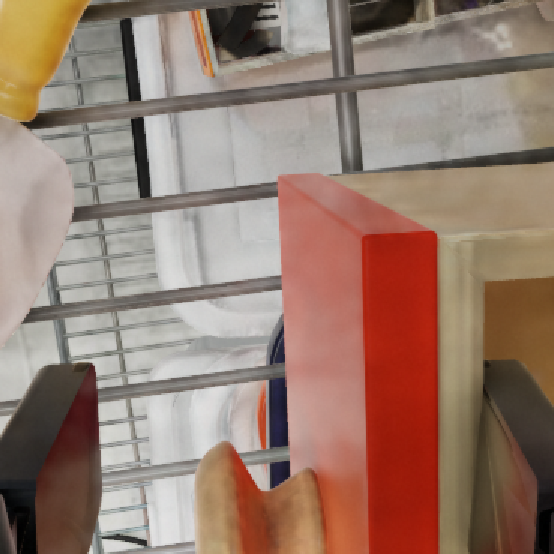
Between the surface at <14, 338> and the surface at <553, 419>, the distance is 883 mm.
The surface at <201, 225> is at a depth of 629 mm.
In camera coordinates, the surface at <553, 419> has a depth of 108 mm.
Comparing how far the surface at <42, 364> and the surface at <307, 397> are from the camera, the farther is the surface at <42, 364>.
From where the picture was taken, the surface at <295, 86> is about 206 mm away.
